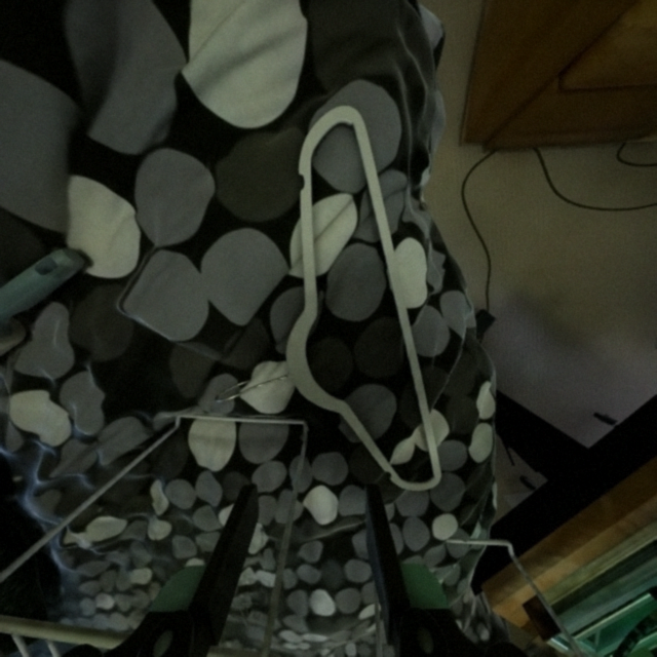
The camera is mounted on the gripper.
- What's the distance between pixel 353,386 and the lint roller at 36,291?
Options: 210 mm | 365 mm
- 365 mm
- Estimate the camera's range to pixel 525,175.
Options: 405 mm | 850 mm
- 850 mm
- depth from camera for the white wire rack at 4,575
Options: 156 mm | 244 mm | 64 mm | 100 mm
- 156 mm
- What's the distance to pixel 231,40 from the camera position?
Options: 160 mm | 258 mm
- 160 mm
